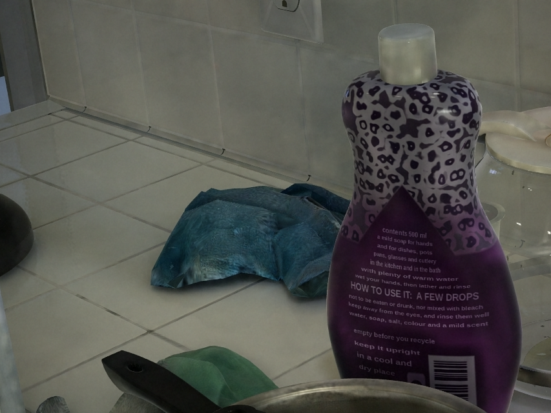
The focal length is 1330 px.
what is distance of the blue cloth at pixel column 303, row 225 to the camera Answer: 37.2 inches
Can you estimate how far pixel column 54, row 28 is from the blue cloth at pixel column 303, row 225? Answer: 20.0 inches
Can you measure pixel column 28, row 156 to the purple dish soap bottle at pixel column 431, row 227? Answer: 26.0 inches
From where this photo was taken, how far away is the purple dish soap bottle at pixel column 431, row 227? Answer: 25.9 inches
